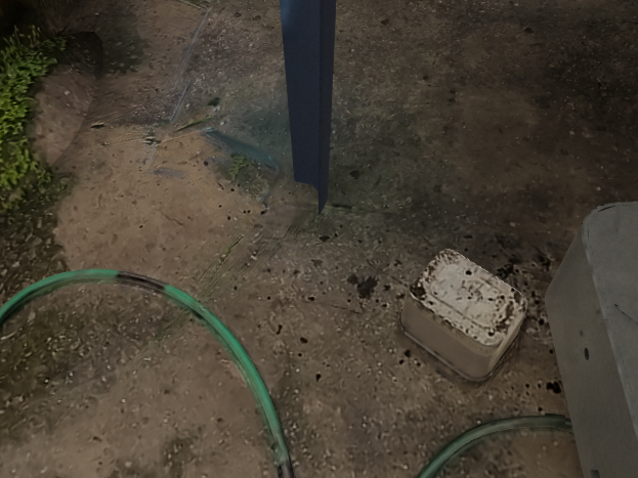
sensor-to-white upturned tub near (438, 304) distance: 774mm
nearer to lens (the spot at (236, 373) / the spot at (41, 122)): The spot at (236, 373)
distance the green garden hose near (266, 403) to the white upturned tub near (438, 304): 285mm
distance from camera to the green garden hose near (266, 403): 820mm
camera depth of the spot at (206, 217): 1021mm
